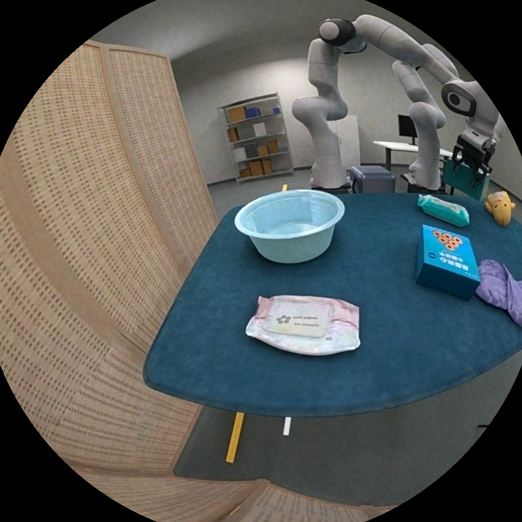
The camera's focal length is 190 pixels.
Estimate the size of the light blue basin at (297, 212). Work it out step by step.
Actual span ~ 20.7 cm
Edges: (236, 226), (334, 226)
Span in pixels = 334 - 236 = 98 px
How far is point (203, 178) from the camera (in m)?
1.103
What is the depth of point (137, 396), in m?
0.474
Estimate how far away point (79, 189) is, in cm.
35.6
